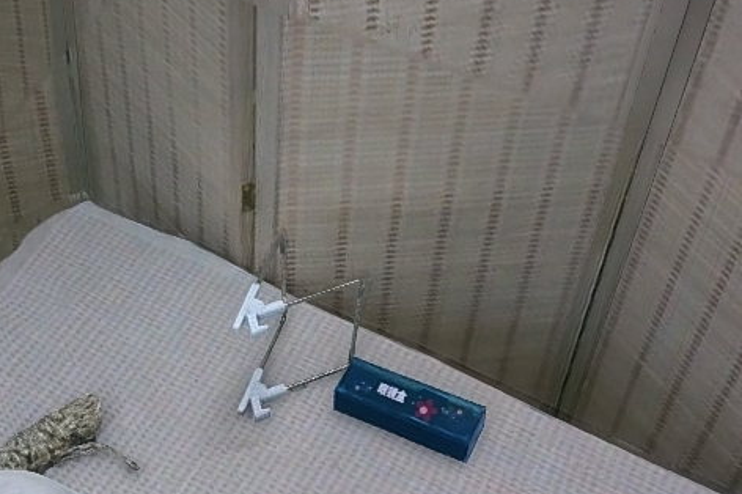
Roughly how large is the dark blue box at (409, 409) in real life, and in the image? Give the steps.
Physical size ≈ 17.1 cm
Edge pixels: (338, 382), (479, 436)
Size in pixels = √((479 - 338)² + (436 - 382)²) = 151 px
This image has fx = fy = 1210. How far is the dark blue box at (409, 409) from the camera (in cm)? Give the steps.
Depth = focal length × physical size / size in pixels = 1210 × 17.1 / 151 = 137.0 cm
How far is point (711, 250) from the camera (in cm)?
136.7
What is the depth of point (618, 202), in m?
1.43
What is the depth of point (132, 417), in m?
1.43
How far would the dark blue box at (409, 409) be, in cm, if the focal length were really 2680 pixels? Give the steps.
Depth = focal length × physical size / size in pixels = 2680 × 17.1 / 151 = 303.5 cm
